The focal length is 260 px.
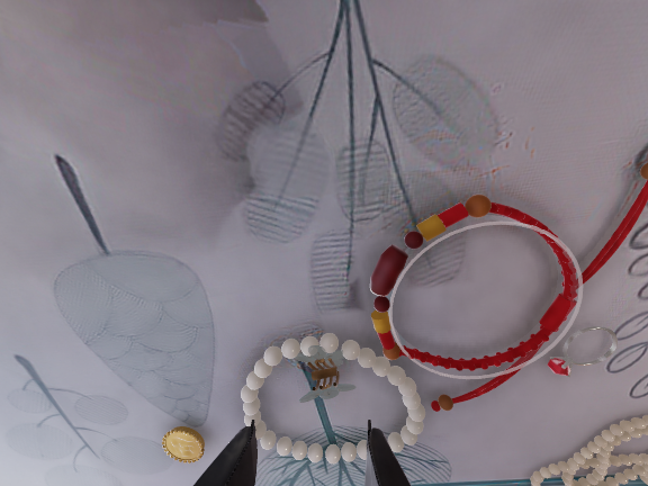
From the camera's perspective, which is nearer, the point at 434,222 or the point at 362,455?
the point at 434,222

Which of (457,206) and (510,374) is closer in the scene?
(457,206)

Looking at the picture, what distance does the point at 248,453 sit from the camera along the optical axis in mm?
71

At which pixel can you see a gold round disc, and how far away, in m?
(178,441), 0.122 m

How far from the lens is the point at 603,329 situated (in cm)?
8.8

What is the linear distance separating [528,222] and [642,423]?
11.1 cm

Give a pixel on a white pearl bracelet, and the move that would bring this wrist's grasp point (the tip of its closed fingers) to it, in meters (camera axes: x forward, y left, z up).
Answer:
[329, 339], offset (0.014, -0.006, 0.027)

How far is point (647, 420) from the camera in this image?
102mm

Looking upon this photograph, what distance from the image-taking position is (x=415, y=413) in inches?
4.08

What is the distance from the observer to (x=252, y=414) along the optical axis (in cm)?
11.0

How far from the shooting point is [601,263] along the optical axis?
7.8 cm

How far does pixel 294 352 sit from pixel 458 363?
0.059m

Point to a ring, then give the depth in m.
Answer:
(560, 369), 0.091 m

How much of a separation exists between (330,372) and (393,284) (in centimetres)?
4.8

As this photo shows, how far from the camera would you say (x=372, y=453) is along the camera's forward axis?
0.066 meters

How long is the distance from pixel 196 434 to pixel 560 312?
6.18 inches

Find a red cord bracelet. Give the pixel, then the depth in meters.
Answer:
[459, 217], 0.070 meters

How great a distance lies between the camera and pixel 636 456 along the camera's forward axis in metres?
0.110

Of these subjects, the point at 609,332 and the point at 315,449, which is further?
the point at 315,449

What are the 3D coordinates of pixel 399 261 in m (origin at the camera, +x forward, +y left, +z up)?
(0.073, -0.022, -0.006)

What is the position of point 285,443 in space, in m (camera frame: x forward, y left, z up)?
(0.118, 0.017, -0.093)
